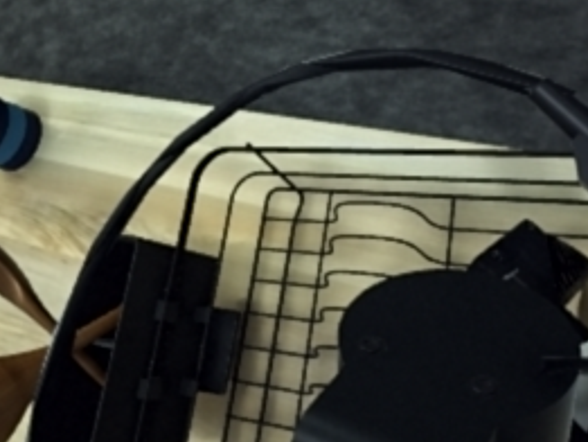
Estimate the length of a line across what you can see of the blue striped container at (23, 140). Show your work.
True size ≈ 6.8 cm
Endpoints: (11, 171), (35, 113)
Apparent size = √((35 - 11)² + (171 - 113)²) = 63 px
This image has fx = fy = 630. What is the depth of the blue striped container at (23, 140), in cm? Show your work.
Depth = focal length × true size / apparent size = 630 × 6.8 / 63 = 68.0 cm
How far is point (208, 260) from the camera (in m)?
0.509
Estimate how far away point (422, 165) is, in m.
0.523
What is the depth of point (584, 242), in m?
0.459
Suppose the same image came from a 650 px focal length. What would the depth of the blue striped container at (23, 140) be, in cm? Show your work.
Depth = focal length × true size / apparent size = 650 × 6.8 / 63 = 70.2 cm
